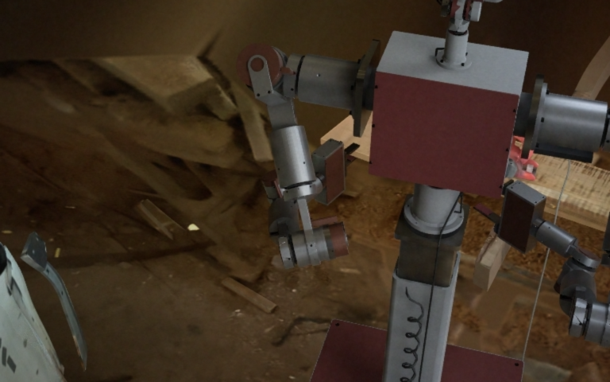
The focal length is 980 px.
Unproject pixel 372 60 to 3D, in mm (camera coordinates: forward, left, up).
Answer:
(2021, -140, 270)

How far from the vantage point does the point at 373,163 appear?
2.073 meters

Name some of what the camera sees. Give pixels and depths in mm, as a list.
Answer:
- flat rectangular offcut (175, 231): 3657 mm
- short brown stick (259, 298): 3414 mm
- plank (573, 216): 2532 mm
- long wooden beam (488, 269): 2399 mm

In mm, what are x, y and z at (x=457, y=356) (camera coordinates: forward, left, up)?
(2848, -445, -482)

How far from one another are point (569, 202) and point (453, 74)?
76.9 cm

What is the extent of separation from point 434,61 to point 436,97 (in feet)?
0.272

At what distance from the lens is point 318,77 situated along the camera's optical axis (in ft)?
6.669

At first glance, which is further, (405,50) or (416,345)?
(416,345)

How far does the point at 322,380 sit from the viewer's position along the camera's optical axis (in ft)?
9.101

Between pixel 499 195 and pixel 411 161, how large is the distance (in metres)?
0.195

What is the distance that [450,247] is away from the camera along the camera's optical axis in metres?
2.168

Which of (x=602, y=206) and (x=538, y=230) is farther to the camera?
(x=602, y=206)

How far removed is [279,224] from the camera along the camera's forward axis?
2217 mm

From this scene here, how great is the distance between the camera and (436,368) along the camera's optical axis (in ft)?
7.982

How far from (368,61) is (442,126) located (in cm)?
20.1

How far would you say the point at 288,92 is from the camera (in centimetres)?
207.2

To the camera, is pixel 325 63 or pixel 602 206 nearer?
pixel 325 63

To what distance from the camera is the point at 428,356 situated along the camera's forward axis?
7.915 ft
